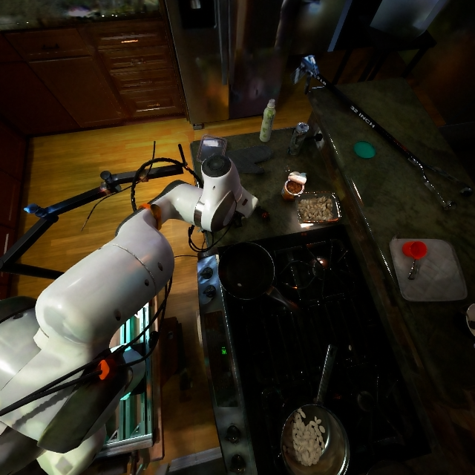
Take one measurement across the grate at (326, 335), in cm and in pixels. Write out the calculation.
True span: about 45.4 cm
Edge pixels: (250, 354), (377, 324)
Apparent span = sqrt((377 - 250)^2 + (354 - 324)^2) = 130 px
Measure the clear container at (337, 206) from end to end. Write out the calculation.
True span: about 18.7 cm
Edge pixels: (296, 208), (339, 206)
Apparent span = sqrt((339 - 296)^2 + (208 - 206)^2) = 43 px
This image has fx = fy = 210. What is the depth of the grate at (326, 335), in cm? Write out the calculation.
Depth = focal length * true span / apparent span = 210 * 45.4 / 130 = 73.3 cm
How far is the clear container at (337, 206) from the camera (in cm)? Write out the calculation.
Depth = focal length * true span / apparent span = 210 * 18.7 / 43 = 91.3 cm
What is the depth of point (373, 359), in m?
0.720
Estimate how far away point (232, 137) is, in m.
1.040
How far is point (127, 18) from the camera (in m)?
1.357
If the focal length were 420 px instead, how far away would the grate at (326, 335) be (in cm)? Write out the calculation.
Depth = focal length * true span / apparent span = 420 * 45.4 / 130 = 146.7 cm
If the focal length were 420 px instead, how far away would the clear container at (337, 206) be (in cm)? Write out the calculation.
Depth = focal length * true span / apparent span = 420 * 18.7 / 43 = 182.7 cm
